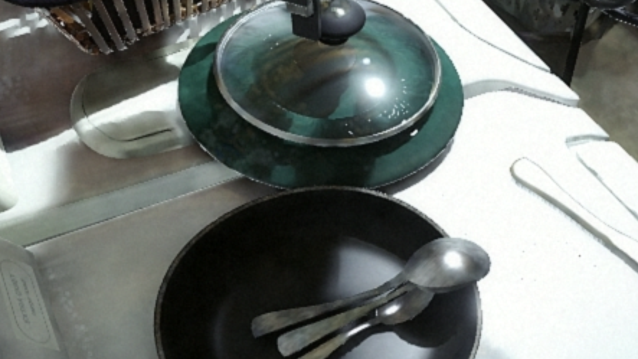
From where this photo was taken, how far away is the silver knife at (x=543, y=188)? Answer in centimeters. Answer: The camera's distance to the silver knife at (x=543, y=188) comes out to 52.1 cm.
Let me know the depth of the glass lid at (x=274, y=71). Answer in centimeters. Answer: The distance from the camera to the glass lid at (x=274, y=71) is 54.8 cm.
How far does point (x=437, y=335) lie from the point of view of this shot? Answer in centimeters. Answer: The range from the camera to point (x=437, y=335) is 43.5 cm.
